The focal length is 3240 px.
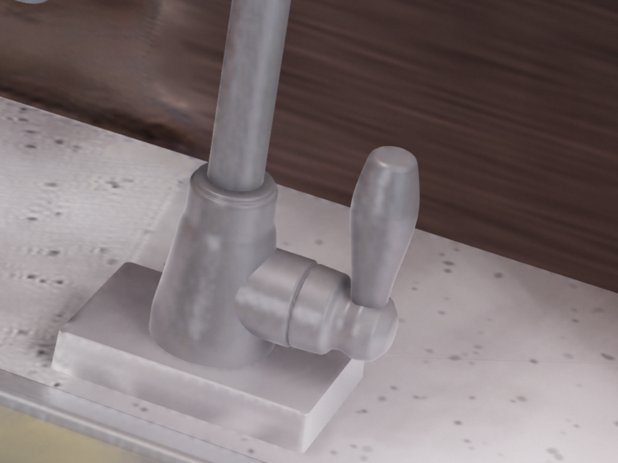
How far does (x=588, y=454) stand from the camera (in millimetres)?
1087

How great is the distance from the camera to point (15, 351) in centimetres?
109.2

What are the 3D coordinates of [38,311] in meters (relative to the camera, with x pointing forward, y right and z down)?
(1.116, -0.093, 0.028)

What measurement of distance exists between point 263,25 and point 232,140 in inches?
1.70

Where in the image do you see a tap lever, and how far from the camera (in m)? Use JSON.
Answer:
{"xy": [373, 207], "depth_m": 1.034}

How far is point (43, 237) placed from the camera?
1.160 metres

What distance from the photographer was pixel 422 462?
1.069m

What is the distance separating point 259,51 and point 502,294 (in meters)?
0.184

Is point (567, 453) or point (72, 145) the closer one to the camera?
point (567, 453)

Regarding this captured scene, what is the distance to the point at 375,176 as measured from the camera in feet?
3.385

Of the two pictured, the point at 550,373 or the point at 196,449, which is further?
the point at 550,373

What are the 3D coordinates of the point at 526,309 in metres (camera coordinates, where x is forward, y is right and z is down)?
(1.164, 0.078, 0.028)

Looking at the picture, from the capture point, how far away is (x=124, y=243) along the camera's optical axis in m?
1.164

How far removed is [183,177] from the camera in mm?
1212

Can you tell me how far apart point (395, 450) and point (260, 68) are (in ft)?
0.454

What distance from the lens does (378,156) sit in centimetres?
103.4

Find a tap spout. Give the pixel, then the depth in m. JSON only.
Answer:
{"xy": [239, 119], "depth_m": 1.041}

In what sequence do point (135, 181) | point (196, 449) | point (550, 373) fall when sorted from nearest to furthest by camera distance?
point (196, 449) < point (550, 373) < point (135, 181)

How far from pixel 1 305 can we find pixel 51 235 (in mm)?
54
